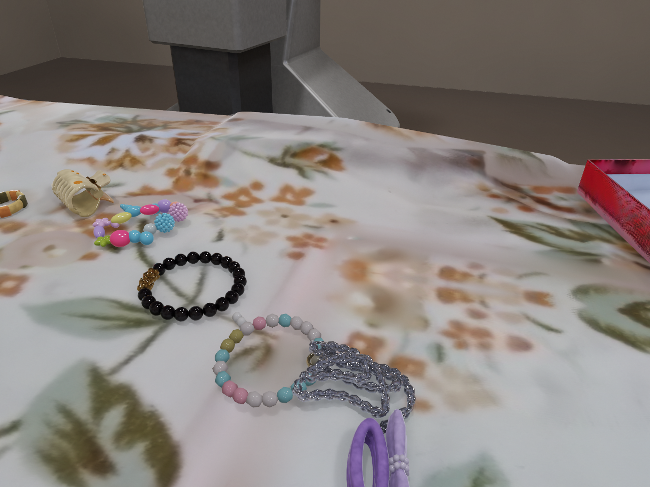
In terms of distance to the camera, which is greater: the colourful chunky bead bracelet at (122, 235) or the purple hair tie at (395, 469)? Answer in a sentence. Of the colourful chunky bead bracelet at (122, 235) and the purple hair tie at (395, 469), the one farther from the camera is the colourful chunky bead bracelet.
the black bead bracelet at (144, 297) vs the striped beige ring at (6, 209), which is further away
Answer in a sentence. Given the black bead bracelet at (144, 297) and the striped beige ring at (6, 209), the farther one from the lens is the striped beige ring.
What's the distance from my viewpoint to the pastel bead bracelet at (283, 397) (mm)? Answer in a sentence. The distance from the camera to the pastel bead bracelet at (283, 397) is 214 mm.
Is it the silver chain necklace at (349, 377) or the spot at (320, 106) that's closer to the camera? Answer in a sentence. Between the silver chain necklace at (349, 377) and the spot at (320, 106), the one more in the foreground is the silver chain necklace at (349, 377).
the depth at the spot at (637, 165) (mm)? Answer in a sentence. Along the camera's viewing axis, the spot at (637, 165) is 398 mm out.
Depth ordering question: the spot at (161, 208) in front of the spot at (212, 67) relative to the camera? Yes
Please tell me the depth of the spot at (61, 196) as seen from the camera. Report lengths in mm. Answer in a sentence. The camera is separated from the spot at (61, 196) by 350 mm.
